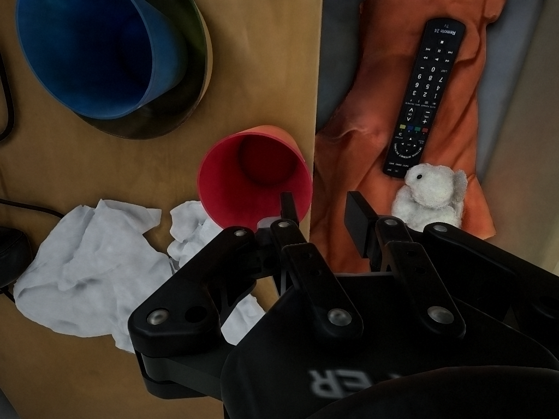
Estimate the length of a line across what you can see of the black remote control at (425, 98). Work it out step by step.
Real size: about 5.1 cm
Edge pixels: (404, 91), (439, 103)
Size in the image = sqrt((439 - 404)^2 + (103 - 91)^2) = 37 px
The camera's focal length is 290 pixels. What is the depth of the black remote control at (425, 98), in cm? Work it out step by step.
Distance from the camera = focal length * real size / size in the image = 290 * 5.1 / 37 = 40.0 cm
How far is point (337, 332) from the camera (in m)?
0.07
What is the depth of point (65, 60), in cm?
18.9
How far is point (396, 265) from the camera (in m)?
0.09
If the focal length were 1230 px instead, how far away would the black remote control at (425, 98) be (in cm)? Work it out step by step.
Distance from the camera = focal length * real size / size in the image = 1230 * 5.1 / 37 = 169.5 cm
